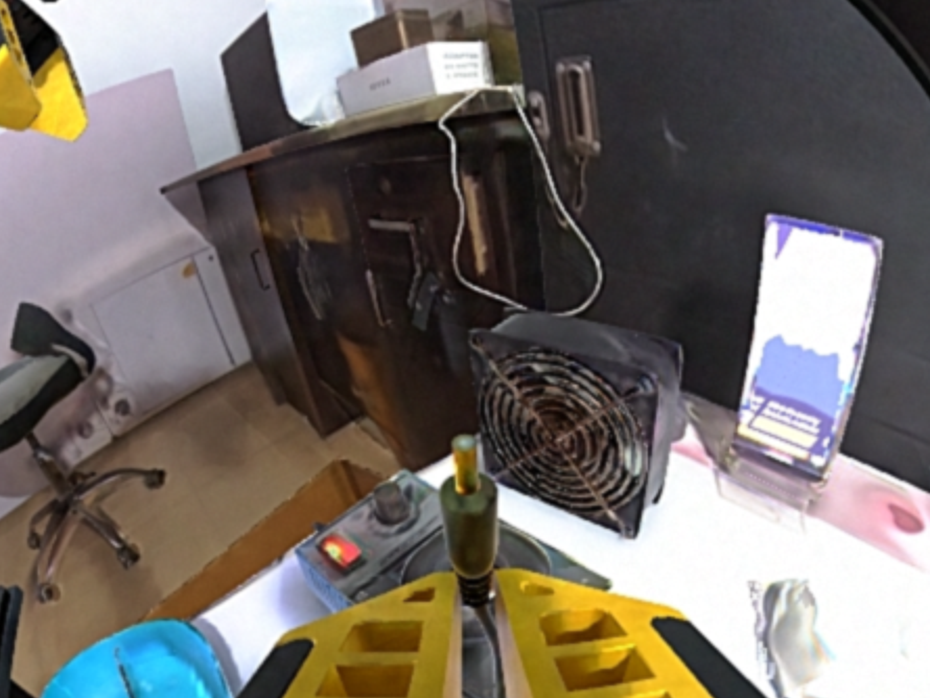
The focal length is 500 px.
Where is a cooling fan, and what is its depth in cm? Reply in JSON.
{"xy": [596, 439], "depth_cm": 26.8}
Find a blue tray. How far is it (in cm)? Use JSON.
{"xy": [182, 684], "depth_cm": 23.7}
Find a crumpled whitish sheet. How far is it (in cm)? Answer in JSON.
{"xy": [830, 617], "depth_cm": 17.8}
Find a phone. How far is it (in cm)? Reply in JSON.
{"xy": [837, 285], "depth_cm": 21.8}
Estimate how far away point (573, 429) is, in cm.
27.3
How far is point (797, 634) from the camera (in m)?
0.193
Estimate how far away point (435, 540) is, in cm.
24.3
